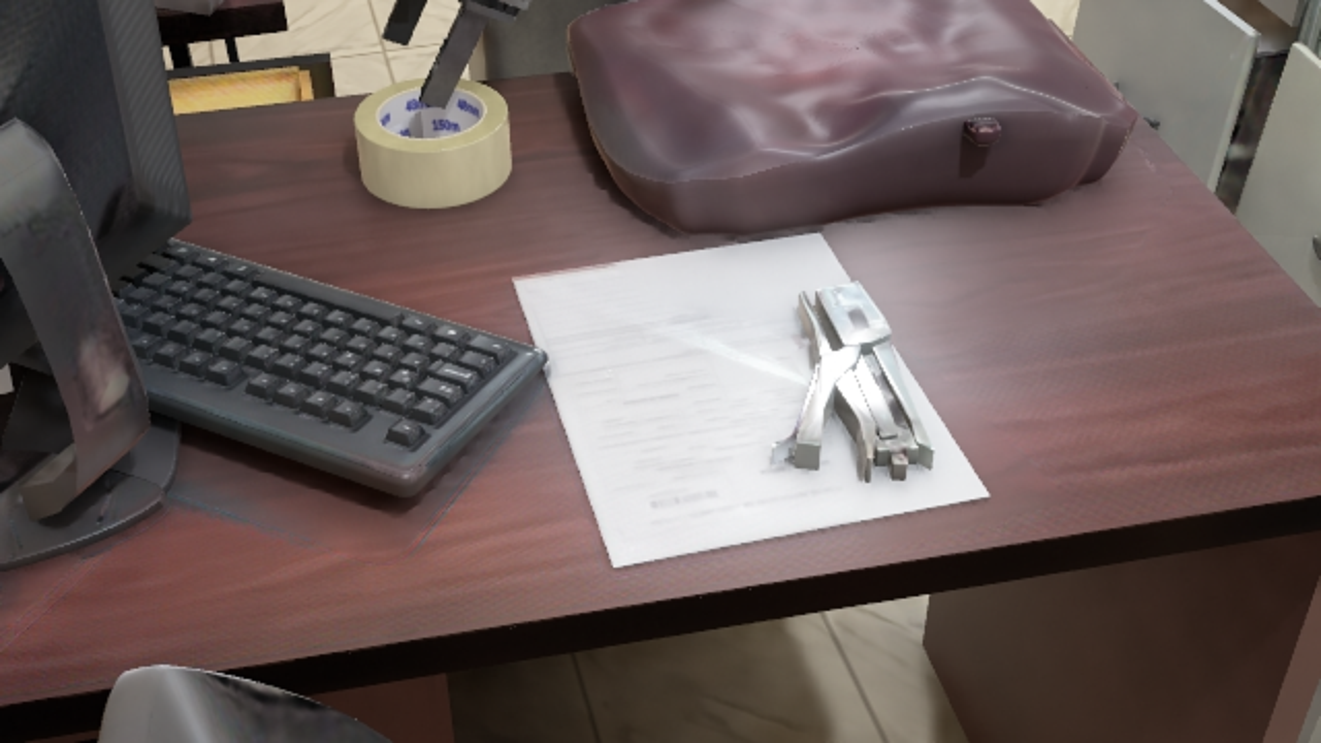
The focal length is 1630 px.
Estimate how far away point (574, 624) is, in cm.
85.6
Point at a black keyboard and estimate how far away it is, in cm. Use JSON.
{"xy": [378, 384], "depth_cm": 94.7}
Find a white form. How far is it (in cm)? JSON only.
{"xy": [667, 422], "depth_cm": 97.2}
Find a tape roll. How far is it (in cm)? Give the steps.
Pixel: (389, 147)
Edge pixels: (357, 143), (509, 143)
Apparent size = 509 − 357 = 152 px
True size ≈ 10.8 cm
Distance = focal length × true size / apparent size = 1630 × 10.8 / 152 = 115.8 cm
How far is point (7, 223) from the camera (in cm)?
77.3
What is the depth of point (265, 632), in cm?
84.3
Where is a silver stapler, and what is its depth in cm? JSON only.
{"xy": [880, 426], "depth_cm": 94.3}
